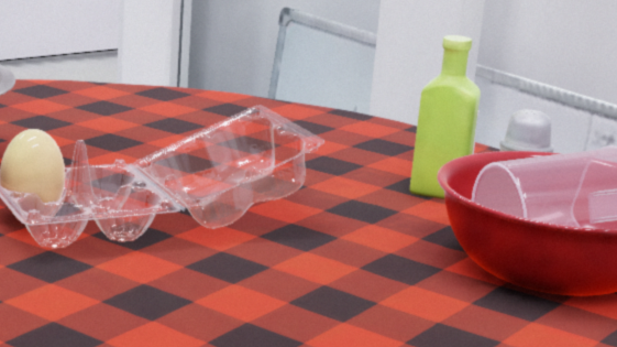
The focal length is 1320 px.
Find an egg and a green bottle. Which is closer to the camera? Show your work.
Egg: at (25, 156), depth ≈ 87.2 cm
Green bottle: at (454, 97), depth ≈ 96.6 cm
Depths: 87.2 < 96.6
Answer: egg
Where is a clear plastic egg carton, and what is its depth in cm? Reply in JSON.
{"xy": [240, 163], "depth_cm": 97.3}
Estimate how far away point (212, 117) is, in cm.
118.8
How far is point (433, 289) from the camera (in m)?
0.827
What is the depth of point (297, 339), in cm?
74.7
